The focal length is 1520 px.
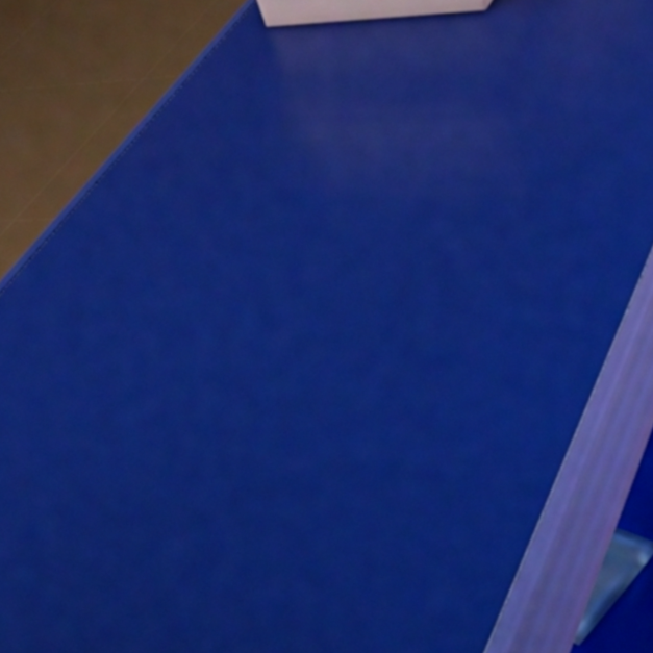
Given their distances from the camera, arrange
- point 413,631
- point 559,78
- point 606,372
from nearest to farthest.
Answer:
point 413,631, point 606,372, point 559,78

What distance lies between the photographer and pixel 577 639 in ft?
3.567

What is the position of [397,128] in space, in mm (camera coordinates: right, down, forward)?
(41, -115, 884)

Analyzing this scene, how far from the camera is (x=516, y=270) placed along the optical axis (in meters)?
0.736

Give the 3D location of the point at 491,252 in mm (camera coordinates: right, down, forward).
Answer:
(82, -37, 754)

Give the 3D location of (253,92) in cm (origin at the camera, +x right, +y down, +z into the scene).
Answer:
(-4.7, -15.0, 98.0)

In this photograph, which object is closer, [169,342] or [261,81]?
[169,342]

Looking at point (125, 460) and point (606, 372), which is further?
point (125, 460)

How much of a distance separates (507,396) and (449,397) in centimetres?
2.7

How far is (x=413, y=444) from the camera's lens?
0.655m

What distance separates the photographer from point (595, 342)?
26.52 inches

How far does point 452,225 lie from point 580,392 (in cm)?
16.3

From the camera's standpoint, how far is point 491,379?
67.5 centimetres

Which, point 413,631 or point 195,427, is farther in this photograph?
point 195,427

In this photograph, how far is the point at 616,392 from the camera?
0.646 meters

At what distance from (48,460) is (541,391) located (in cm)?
23.9

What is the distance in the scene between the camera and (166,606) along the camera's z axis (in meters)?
0.621

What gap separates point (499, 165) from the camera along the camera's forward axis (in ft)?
2.684

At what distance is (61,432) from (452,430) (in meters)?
0.203

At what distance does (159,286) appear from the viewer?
82.3 cm

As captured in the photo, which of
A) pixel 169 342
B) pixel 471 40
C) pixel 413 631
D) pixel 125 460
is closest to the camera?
pixel 413 631

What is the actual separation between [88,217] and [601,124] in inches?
12.12

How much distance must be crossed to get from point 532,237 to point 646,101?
12.8 cm
